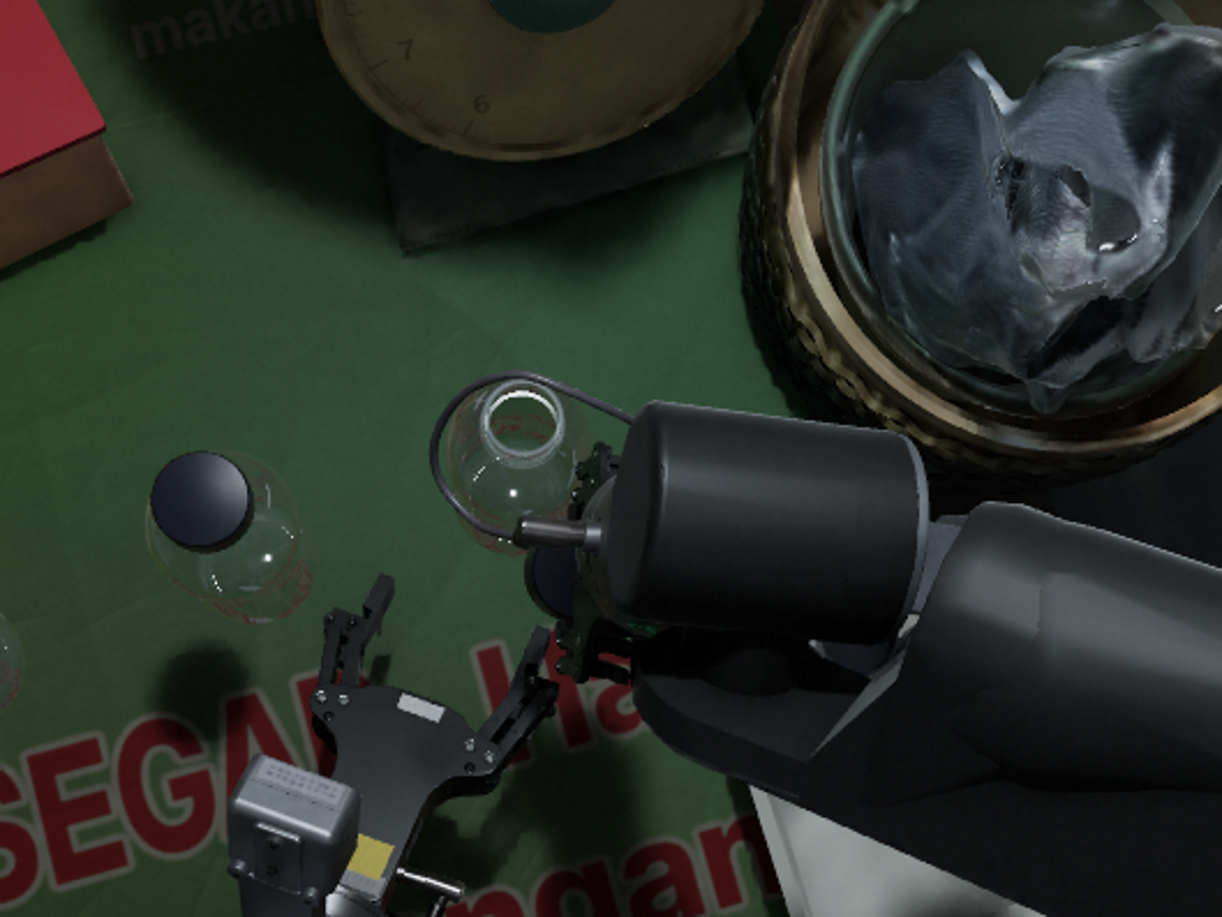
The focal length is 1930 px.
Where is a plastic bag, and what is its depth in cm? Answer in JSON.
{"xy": [1100, 167], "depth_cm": 76.5}
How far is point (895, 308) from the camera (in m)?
0.886
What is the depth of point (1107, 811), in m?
0.469
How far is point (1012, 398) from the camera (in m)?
0.892
